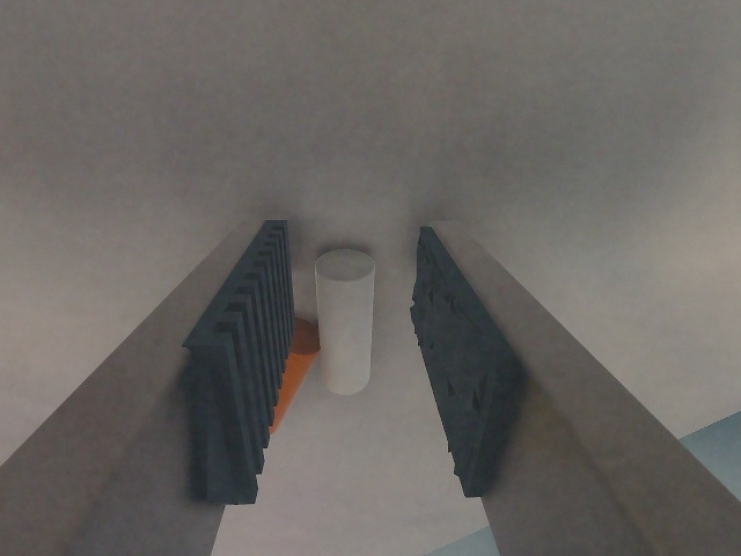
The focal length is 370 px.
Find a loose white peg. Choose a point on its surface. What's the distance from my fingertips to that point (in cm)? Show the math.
Where the fingertips would meet: at (351, 276), depth: about 7.6 cm
Loose white peg: at (351, 349), depth: about 9.4 cm
Ahead = object depth - fingertip depth = 9.4 - 7.6 = 1.8 cm
Right of the fingertips: about -0.1 cm
Down from the fingertips: about 1.9 cm
Total distance = sqrt(ahead^2 + right^2 + down^2) = sqrt(1.8^2 + (-0.1)^2 + 1.9^2) = 2.6 cm
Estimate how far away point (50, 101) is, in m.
0.071
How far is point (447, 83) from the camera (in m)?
0.073
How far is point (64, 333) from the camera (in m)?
0.104
